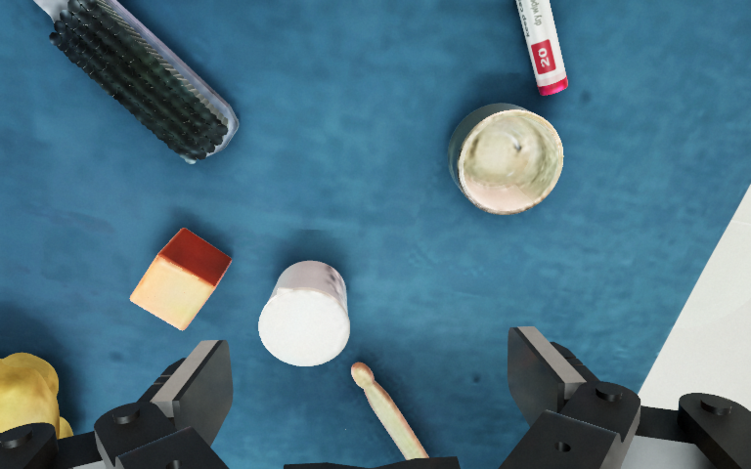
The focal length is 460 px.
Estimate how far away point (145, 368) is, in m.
0.345
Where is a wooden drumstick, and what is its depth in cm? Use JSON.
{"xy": [366, 382], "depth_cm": 33.8}
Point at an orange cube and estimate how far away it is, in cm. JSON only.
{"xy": [193, 271], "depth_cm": 27.3}
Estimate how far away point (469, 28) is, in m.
0.264
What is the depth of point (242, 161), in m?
0.288
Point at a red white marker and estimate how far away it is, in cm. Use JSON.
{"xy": [552, 72], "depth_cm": 25.9}
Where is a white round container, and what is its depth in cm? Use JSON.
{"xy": [305, 277], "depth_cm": 28.9}
